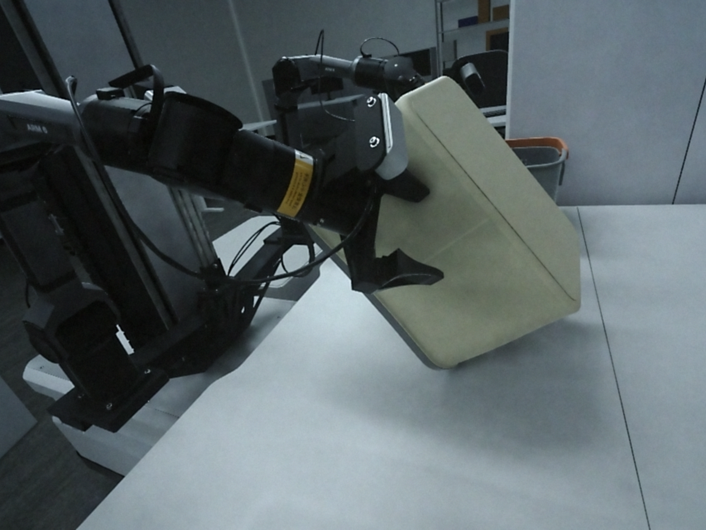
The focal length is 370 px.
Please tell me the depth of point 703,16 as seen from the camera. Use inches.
30.3 inches.

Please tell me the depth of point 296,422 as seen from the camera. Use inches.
21.0 inches.

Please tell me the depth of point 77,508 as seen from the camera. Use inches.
50.6 inches.

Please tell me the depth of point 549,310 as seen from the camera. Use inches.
16.6 inches.

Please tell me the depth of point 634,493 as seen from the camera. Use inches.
15.1 inches.

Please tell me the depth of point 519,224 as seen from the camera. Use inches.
16.7 inches.

